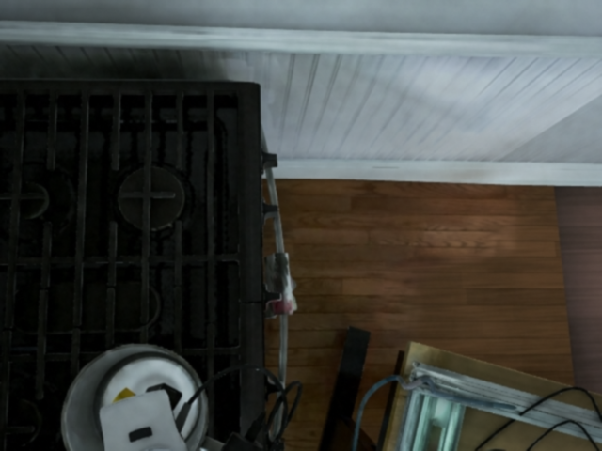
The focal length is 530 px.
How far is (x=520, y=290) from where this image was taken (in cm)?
189.1

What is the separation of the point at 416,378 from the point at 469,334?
3.328 feet

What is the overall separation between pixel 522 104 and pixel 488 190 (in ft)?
2.31

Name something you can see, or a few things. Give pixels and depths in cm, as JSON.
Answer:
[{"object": "stove grate", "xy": [39, 358], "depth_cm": 80.3}]

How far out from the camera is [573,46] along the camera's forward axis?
0.97 m

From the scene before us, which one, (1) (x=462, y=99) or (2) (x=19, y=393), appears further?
(1) (x=462, y=99)

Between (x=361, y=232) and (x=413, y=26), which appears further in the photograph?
(x=361, y=232)

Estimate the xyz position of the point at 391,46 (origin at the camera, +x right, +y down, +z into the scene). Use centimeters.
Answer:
(16.2, -31.9, 95.3)

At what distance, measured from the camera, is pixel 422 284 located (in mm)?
1865

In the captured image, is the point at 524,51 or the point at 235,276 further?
the point at 524,51

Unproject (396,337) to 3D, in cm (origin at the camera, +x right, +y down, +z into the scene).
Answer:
(32.6, 38.4, 182.7)

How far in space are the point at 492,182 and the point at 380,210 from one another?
1.399 ft

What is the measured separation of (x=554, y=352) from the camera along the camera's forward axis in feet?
6.12

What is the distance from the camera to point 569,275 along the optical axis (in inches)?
75.45

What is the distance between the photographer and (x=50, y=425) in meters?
0.85

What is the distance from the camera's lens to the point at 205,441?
726 mm

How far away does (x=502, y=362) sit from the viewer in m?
1.84

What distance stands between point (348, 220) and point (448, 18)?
40.46 inches
